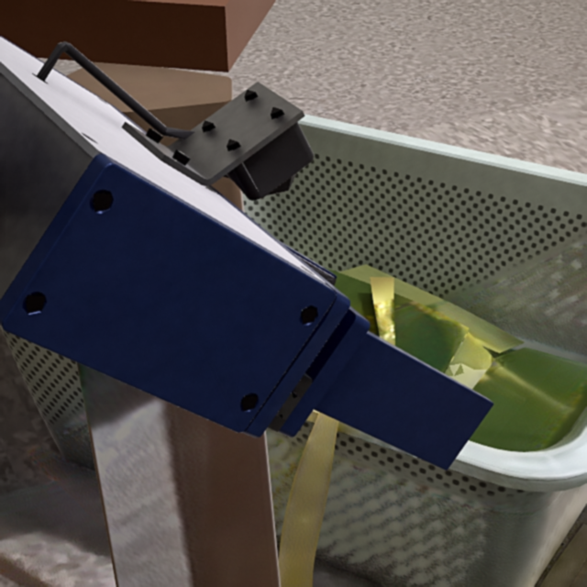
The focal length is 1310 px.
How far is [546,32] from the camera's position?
1.771 meters

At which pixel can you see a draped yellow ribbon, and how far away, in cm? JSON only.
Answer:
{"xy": [305, 530], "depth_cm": 74.3}

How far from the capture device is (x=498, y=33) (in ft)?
5.815

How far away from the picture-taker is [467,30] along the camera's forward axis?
5.856ft

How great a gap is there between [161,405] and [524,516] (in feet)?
0.843

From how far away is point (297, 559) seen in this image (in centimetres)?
74.0

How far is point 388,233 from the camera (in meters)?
1.120

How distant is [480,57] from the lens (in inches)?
66.81

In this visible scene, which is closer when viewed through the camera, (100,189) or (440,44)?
(100,189)

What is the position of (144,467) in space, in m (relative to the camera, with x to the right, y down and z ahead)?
(-0.073, 0.085, 0.637)

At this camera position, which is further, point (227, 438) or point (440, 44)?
point (440, 44)

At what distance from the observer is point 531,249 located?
3.458ft

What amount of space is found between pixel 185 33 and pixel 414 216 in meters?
0.551

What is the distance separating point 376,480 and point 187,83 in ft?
1.059

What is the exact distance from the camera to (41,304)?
28.5 centimetres

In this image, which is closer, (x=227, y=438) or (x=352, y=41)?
(x=227, y=438)

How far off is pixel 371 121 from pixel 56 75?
1.140 m

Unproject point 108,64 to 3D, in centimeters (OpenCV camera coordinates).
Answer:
(-8.3, -10.3, 58.9)
